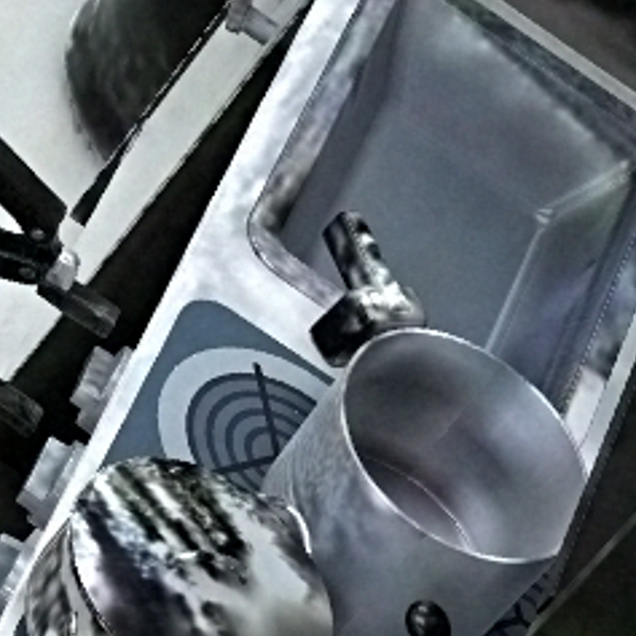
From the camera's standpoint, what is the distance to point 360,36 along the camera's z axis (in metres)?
2.46

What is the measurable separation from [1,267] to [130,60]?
827 millimetres

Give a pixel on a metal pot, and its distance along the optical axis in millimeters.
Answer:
(151, 580), 2079 millimeters

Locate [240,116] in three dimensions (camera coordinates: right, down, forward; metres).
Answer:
(-0.039, -0.101, 2.626)

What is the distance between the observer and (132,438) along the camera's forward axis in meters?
2.21

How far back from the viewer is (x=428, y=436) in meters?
2.27

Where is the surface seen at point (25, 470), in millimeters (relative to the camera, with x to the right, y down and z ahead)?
(-158, 82, 2811)

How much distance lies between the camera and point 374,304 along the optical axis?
2.21 metres

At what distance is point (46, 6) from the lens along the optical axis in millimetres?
3191

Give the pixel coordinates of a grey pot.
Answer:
(438, 438)

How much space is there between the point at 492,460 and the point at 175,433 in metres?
0.14

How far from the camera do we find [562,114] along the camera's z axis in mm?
2523

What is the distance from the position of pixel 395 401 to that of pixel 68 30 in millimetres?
976

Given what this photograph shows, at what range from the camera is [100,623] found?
205.9 cm

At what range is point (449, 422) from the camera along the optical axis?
2260 mm
